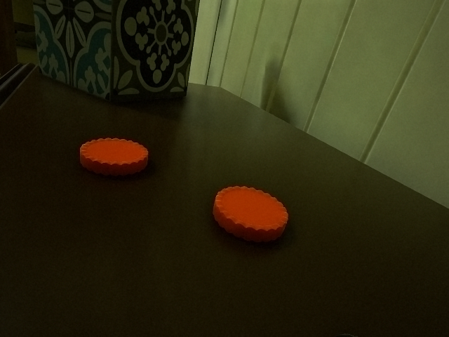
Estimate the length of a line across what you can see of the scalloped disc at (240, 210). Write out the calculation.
Real span ≈ 3.0 cm
Endpoints: (214, 201), (285, 226)
Span in the image = √((285 - 214)² + (226 - 201)²) = 75 px
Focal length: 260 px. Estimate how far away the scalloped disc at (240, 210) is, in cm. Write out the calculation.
Depth = focal length × real span / span in the image = 260 × 3.0 / 75 = 10.4 cm
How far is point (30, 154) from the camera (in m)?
0.125
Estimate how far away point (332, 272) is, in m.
0.095
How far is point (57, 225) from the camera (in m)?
0.088
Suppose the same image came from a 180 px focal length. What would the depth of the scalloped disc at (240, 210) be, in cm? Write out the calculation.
Depth = focal length × real span / span in the image = 180 × 3.0 / 75 = 7.2 cm
